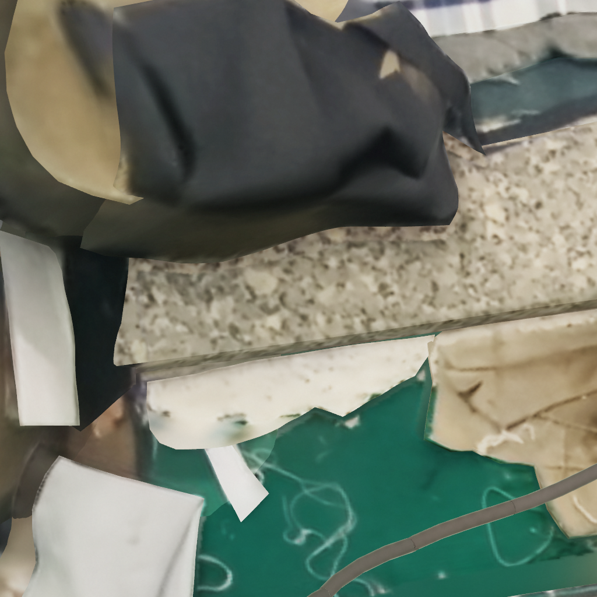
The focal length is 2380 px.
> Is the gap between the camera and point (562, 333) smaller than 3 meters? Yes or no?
yes
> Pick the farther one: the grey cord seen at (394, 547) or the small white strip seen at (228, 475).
small white strip
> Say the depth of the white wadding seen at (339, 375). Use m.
1.38
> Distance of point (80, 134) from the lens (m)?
1.32
